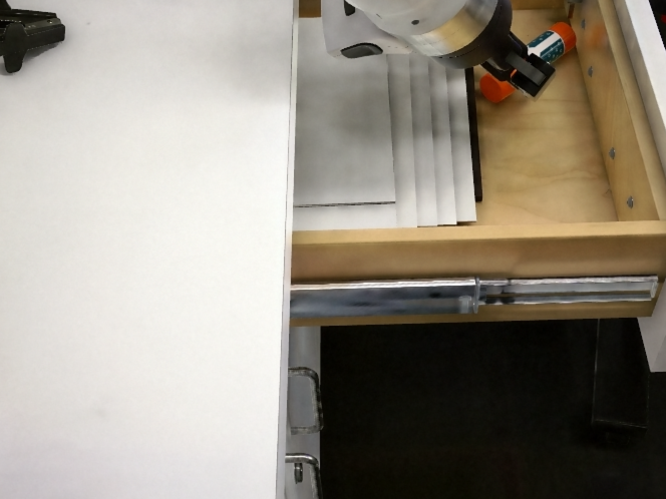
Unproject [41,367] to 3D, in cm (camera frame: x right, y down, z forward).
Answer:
(-15.4, 6.2, 51.7)

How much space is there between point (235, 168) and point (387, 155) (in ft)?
0.677

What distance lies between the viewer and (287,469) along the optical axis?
81.8 centimetres

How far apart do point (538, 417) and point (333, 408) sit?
1.007 ft

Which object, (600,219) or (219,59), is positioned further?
(600,219)

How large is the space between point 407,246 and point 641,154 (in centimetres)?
18.7

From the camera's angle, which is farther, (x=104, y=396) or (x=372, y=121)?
(x=372, y=121)

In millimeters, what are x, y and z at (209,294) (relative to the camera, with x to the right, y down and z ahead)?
(-69, 25, 541)

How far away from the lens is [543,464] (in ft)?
4.580

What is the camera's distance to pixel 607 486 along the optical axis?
53.93 inches

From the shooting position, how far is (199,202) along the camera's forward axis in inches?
23.00

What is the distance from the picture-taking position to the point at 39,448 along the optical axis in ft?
1.597

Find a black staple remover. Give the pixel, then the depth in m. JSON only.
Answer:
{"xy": [26, 25], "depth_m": 0.669}

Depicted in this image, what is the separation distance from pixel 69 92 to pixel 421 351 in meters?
0.967

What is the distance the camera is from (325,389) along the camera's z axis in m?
1.492

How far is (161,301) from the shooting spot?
0.540m

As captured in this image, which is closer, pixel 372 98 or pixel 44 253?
pixel 44 253

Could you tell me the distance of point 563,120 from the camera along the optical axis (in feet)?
2.738
